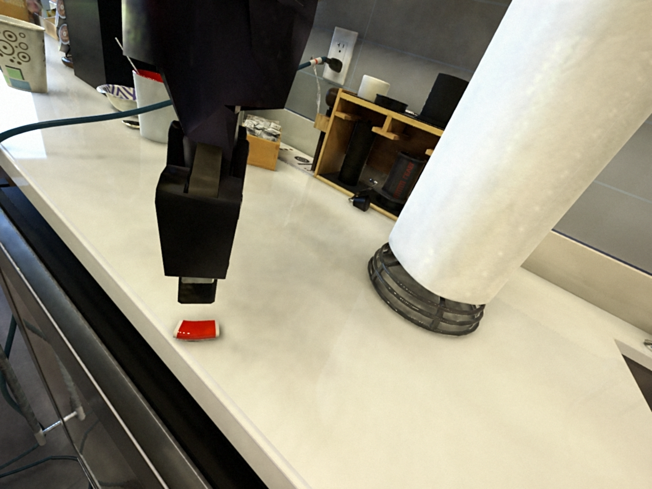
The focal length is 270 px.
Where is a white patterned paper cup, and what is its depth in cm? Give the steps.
Pixel: (30, 73)
Endpoints: (23, 21), (23, 91)
Apparent size = 91 - 21 = 70 px
Physical size: about 13.8 cm
Depth = focal length * physical size / apparent size = 270 * 13.8 / 70 = 53.2 cm
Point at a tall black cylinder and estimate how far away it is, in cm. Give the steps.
Pixel: (363, 130)
Endpoints: (344, 183), (370, 120)
Apparent size = sqrt((370 - 344)^2 + (183 - 120)^2) = 68 px
Physical size: about 15.0 cm
Depth = focal length * physical size / apparent size = 270 * 15.0 / 68 = 59.6 cm
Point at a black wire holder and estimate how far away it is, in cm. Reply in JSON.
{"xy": [440, 309], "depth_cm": 30.8}
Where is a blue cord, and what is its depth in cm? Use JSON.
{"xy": [25, 129], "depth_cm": 35.8}
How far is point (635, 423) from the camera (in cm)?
29.6
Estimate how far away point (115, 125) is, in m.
0.546
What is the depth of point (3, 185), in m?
0.468
